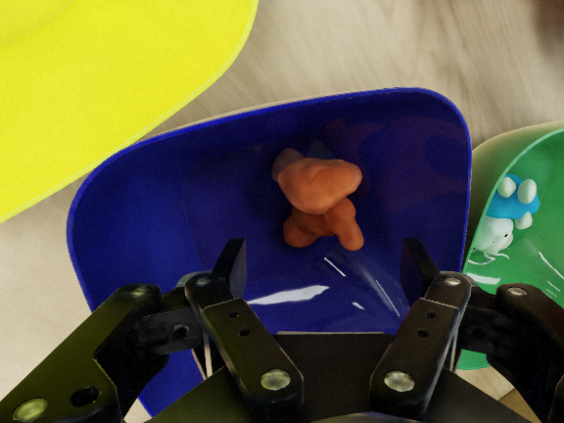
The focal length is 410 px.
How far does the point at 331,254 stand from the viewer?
315mm

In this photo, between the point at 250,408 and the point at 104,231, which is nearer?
the point at 250,408

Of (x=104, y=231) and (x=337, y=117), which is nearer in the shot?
(x=104, y=231)

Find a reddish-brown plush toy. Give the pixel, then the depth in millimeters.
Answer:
[336, 180], 234 millimeters

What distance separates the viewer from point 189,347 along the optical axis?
136mm

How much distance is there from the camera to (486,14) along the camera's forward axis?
26.3cm

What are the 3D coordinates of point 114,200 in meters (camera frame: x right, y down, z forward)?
(-0.079, -0.005, 0.202)

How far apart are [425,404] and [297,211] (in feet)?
0.626

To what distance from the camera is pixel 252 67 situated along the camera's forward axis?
239 millimetres

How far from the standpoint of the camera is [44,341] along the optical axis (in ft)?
0.942

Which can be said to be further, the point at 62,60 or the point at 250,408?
the point at 62,60

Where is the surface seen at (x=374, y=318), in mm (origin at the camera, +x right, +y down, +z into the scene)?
(68, 78, 298)

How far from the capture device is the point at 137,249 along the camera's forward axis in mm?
230

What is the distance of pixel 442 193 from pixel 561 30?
0.169 meters

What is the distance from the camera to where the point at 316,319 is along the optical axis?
30.2 centimetres

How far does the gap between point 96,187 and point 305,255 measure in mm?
167

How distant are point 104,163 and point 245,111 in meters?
0.056

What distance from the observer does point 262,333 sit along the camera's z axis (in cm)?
10.1
